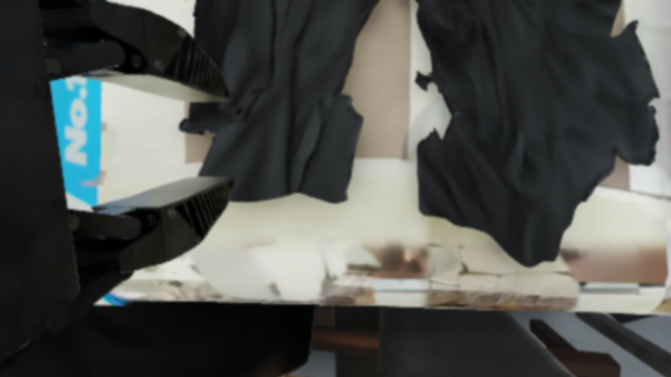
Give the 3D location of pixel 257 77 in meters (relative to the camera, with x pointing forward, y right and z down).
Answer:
(0.295, -0.072, -0.104)

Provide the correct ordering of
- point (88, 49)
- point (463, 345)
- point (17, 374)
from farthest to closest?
point (17, 374) > point (463, 345) > point (88, 49)

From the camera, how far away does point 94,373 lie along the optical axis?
0.544m

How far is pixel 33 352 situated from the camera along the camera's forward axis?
1.919ft

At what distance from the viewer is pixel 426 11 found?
0.271 m

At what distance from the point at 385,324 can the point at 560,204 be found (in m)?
0.242

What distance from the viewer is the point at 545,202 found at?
10.05 inches

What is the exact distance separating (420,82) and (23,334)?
276mm

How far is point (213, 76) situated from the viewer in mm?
154

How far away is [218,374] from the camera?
1.710 feet

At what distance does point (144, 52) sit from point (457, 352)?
0.334 metres

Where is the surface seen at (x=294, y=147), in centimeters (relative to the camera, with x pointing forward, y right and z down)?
(29.0, -3.7, -3.8)

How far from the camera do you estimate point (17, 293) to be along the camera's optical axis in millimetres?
63

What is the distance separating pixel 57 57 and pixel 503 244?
28.8 cm

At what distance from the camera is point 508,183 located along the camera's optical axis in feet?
0.853

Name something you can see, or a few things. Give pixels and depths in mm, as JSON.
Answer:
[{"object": "black garment", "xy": [570, 117], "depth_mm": 252}]

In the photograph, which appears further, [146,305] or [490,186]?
[146,305]

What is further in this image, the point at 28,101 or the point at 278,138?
the point at 278,138
